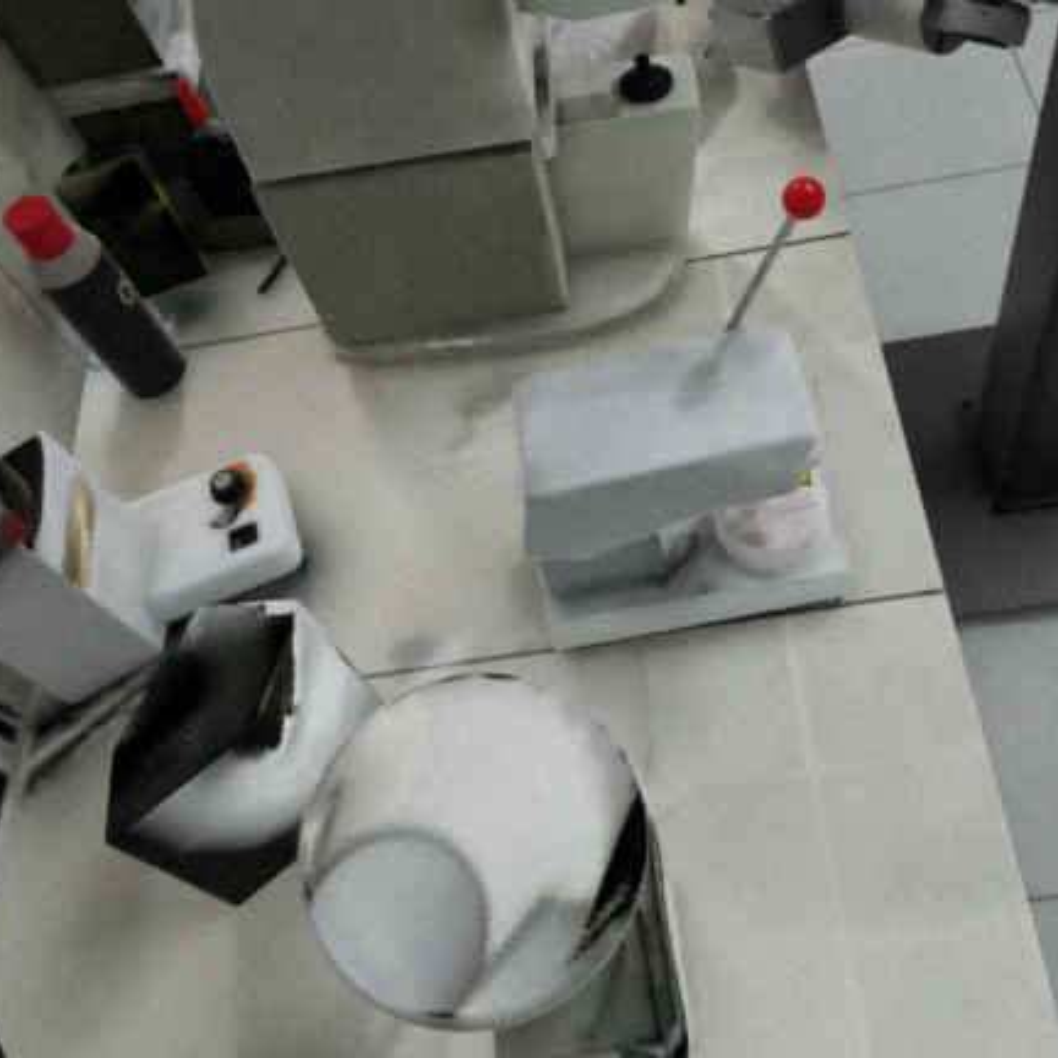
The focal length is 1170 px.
How far does the small light-grey machine located at [606, 466] lie from the point of view of this shot? I need it in centimetres. A rough figure will do. Say it as you would aloud.
Fifty-eight centimetres
Estimate the distance that separates the dark bottle located at [96, 292] and the small light-grey machine located at [606, 466]. I need it in centimetres. A rough figure will do. Say it as you would aloud.
Forty-four centimetres
How wide does the hand have to open to take the dark bottle located at [96, 292]? I need it in centimetres. A rough figure will do. Say it as you would aloud.
Five centimetres
What's the real length of the dark bottle located at [96, 292], longest dimension? I need it in centimetres. A rough figure will do. Say it as you would aloud.
Eighteen centimetres
